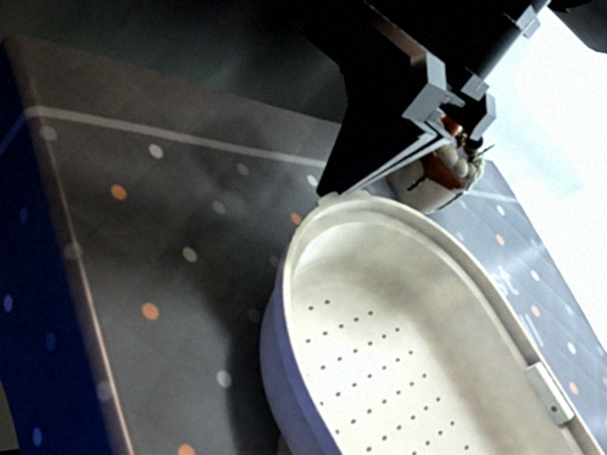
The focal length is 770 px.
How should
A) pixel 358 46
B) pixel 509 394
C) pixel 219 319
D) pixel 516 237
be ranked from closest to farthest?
1. pixel 358 46
2. pixel 219 319
3. pixel 509 394
4. pixel 516 237

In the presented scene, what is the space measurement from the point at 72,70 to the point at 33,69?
2.4cm

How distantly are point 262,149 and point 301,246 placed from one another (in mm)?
123

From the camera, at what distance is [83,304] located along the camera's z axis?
34.4cm

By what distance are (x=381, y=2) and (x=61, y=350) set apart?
0.235 meters

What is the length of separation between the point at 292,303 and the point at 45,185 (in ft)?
0.483

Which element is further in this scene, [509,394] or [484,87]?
[509,394]

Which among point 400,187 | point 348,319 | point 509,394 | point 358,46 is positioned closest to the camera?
point 358,46

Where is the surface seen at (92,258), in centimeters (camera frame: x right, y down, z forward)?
(-9.9, 1.4, 35.9)

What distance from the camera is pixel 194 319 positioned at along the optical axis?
1.249ft

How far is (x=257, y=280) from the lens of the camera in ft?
1.405

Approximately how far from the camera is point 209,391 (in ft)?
1.189

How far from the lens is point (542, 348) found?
0.613m

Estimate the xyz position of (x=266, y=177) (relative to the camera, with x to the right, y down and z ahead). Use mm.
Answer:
(-24, -32, 487)

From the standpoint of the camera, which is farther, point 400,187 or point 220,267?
point 400,187

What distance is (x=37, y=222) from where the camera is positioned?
0.373m

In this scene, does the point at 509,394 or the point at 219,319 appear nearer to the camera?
the point at 219,319

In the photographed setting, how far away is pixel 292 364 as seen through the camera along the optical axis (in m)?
0.337

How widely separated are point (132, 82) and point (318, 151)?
15.0 centimetres

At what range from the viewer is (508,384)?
488 millimetres

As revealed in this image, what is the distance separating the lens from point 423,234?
19.28 inches

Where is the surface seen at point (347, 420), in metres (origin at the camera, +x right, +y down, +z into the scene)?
(0.024, 0.103, 0.411)

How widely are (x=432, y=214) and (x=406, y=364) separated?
170 mm
